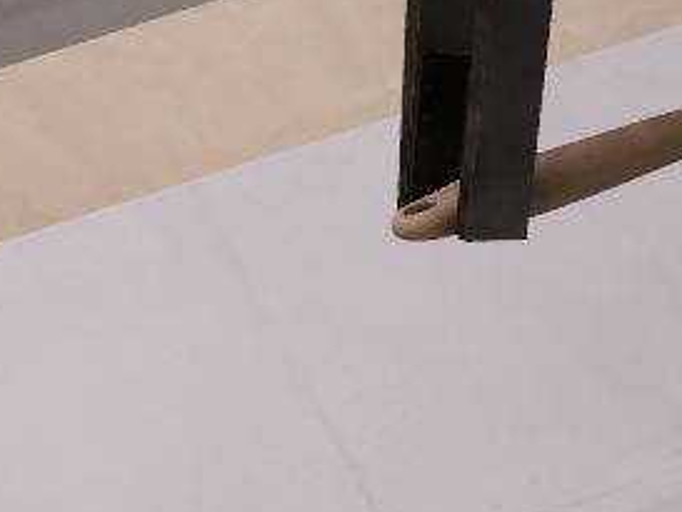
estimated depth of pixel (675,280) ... 7.7 ft
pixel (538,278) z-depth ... 7.8 ft
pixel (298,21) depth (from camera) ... 8.2 ft
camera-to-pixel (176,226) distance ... 7.9 ft
